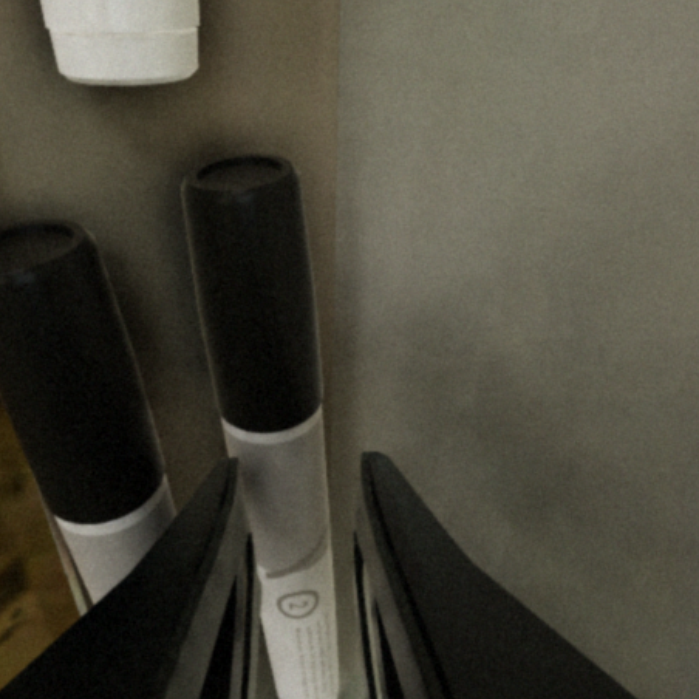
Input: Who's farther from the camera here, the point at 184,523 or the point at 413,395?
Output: The point at 413,395 lies farther out.
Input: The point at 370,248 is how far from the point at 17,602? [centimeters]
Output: Estimated: 125.6 centimeters.
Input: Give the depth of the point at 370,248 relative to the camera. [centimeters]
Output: Depth: 10.2 centimeters.
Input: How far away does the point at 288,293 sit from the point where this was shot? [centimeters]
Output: Estimated at 8.6 centimeters.
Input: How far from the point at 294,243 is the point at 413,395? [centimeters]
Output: Around 3.5 centimeters.
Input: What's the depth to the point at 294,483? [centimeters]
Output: Estimated at 10.6 centimeters.
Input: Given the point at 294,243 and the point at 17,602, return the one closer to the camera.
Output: The point at 294,243 is nearer the lens.
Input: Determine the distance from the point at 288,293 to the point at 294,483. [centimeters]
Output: Close to 3.6 centimeters.
